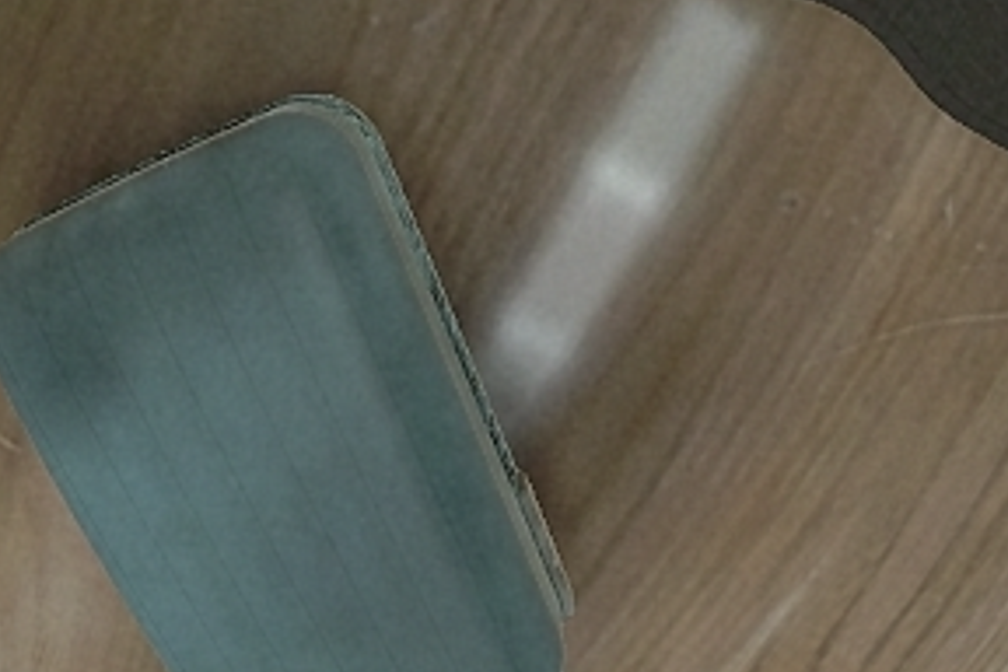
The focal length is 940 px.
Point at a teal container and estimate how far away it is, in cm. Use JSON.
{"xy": [225, 435], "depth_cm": 14.5}
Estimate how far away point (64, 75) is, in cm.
17.2
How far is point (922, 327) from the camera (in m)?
0.191
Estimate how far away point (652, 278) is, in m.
0.187
